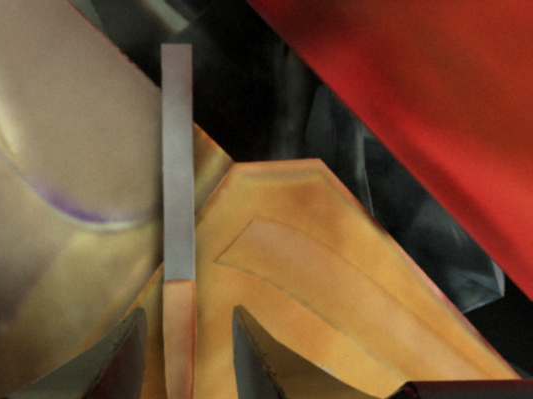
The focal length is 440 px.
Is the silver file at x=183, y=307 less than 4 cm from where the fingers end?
Yes.

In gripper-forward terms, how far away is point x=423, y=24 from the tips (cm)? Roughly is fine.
2 cm.

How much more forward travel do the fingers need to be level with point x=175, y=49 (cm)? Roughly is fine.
8 cm.

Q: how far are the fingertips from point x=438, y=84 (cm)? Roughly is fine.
10 cm.

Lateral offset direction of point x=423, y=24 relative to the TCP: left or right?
Right.

